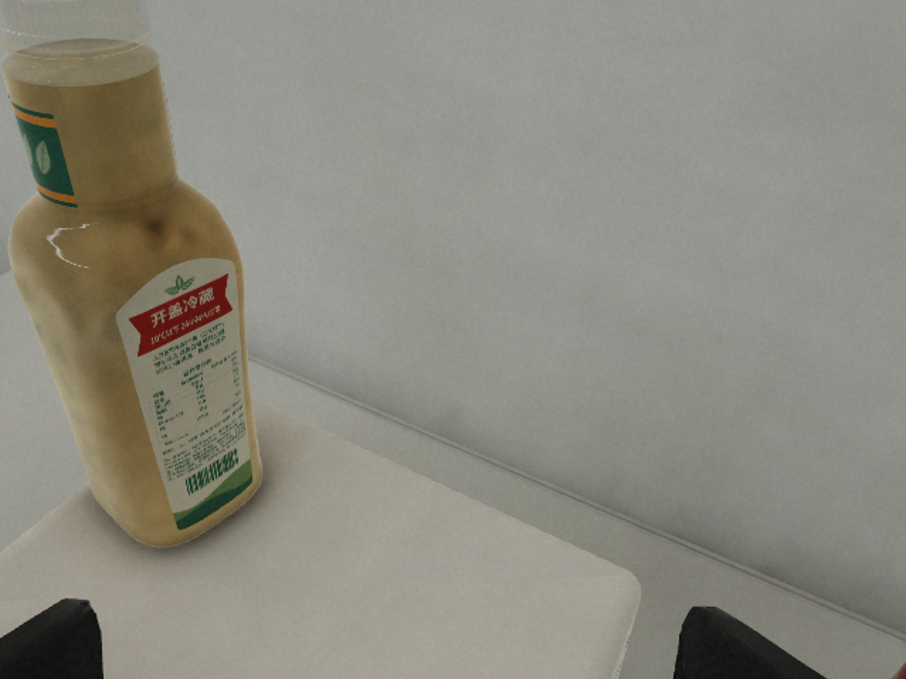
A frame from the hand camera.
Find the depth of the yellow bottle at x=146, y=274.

222 mm

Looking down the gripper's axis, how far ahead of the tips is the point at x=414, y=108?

331 mm

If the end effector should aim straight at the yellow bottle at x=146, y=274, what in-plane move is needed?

77 mm to the left and 45 mm up

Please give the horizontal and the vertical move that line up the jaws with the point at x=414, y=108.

6 mm to the right and 110 mm up

